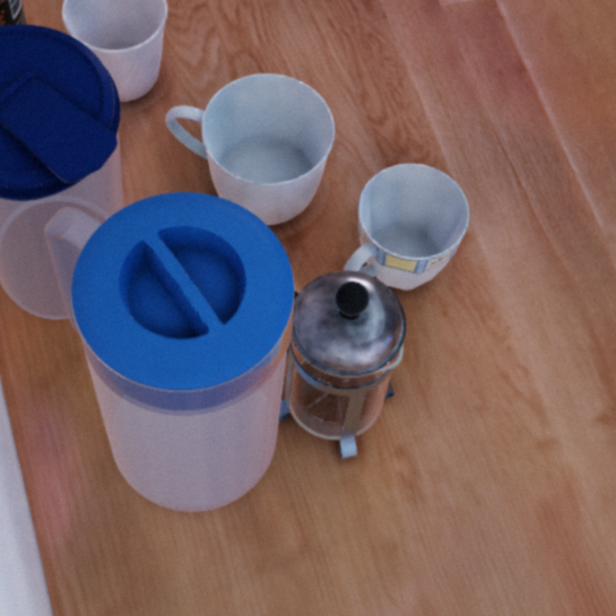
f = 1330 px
Calculate the distance from the french press @ (338, 402) to the container @ (161, 344). Measure in millimetres. Use a full sentence.

A straight line from the french press @ (338, 402) to the container @ (161, 344) would be 197 millimetres long.

Camera-to-small white cup @ (432, 224) range? Measure in millimetres. Use a full sentence.

From the lens, the small white cup @ (432, 224) is about 1058 millimetres away.

Distance, point (135, 367) to the small white cup @ (432, 224)? Measure in millimetres. Use a full sentence.

The distance separating point (135, 367) and the small white cup @ (432, 224) is roughly 379 millimetres.

Find the depth of the container @ (161, 344). Measure in millimetres. Use a full sentence.

From the lens, the container @ (161, 344) is about 753 millimetres away.

